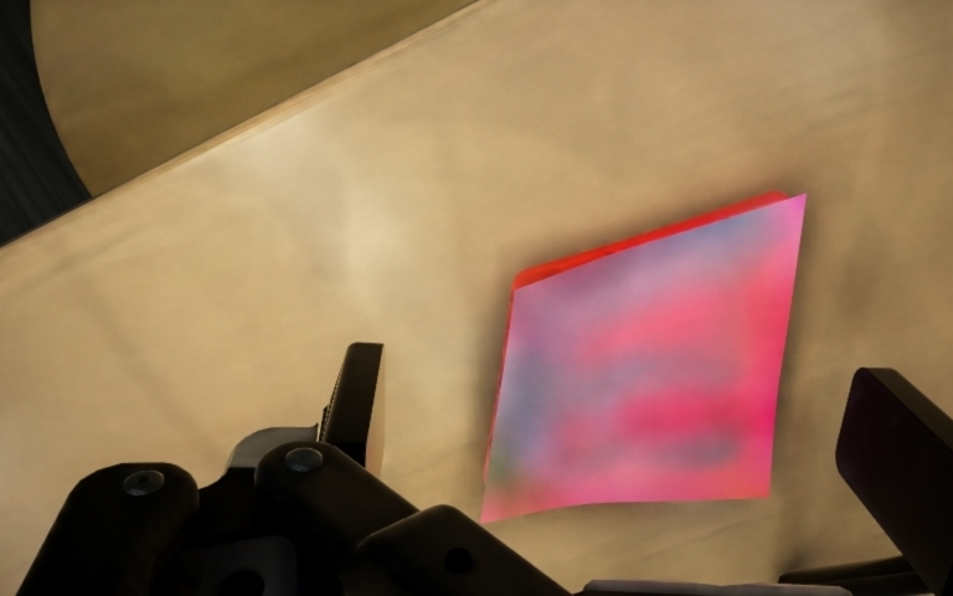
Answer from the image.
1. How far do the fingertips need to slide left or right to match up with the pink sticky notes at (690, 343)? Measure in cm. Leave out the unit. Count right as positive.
2.0
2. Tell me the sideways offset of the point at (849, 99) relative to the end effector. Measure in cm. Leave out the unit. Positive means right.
5.0
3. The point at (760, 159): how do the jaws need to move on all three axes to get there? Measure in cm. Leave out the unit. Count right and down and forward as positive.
(3.3, -3.7, 2.2)
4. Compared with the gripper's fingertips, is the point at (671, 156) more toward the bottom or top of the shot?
top
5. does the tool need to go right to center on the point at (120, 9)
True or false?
false
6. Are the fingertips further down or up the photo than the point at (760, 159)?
down
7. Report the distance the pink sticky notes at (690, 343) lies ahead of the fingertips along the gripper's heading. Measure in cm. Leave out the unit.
1.4
